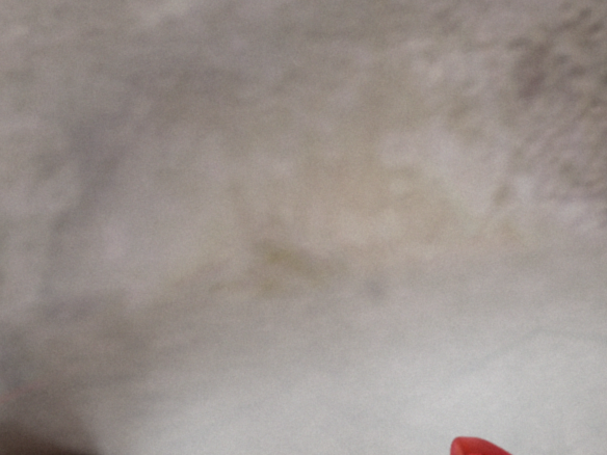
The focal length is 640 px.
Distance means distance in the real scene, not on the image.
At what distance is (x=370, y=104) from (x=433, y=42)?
2.1 centimetres

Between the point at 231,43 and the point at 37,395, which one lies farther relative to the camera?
the point at 37,395

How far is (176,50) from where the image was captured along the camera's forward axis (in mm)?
156

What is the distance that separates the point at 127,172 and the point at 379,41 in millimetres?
70

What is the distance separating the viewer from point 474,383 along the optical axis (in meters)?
0.17

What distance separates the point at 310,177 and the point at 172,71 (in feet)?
0.14

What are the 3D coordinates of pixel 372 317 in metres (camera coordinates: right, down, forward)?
(0.018, 0.023, 0.168)

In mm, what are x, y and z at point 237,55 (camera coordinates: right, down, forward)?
(-16, -42, 155)

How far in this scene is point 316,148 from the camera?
0.523ft

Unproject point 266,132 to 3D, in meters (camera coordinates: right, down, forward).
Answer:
(-0.009, -0.024, 0.159)

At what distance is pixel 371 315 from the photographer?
0.17 m

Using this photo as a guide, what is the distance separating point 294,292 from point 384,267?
0.078ft

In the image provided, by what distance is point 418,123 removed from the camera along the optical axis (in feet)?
0.52

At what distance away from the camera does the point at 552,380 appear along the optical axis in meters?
0.17

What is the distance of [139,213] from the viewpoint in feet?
0.54

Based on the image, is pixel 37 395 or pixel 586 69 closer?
pixel 586 69

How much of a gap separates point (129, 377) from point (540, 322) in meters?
0.11

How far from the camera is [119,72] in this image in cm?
15.7

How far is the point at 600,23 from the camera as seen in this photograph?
0.15 meters

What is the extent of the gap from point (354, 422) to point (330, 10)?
0.350 feet
